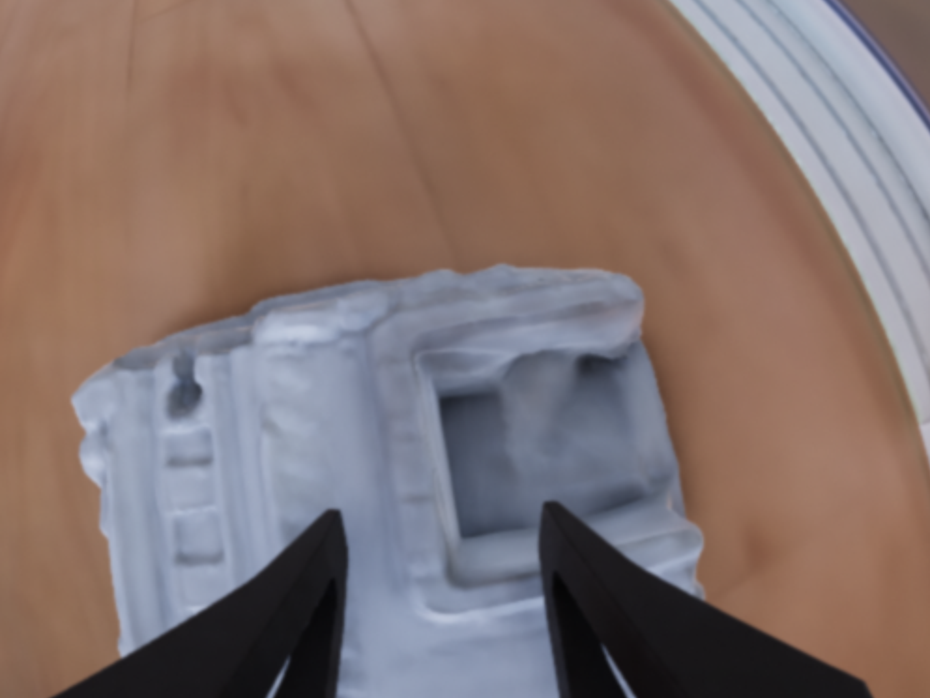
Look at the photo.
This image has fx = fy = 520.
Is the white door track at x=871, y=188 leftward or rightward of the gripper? right
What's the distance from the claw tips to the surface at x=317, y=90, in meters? 0.24m
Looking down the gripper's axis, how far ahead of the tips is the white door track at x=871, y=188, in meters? 0.17m
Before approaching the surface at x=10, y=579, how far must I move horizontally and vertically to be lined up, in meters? 0.21m left / 0.11m down
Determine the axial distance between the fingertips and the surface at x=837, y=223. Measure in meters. 0.15m
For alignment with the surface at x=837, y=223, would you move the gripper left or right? right
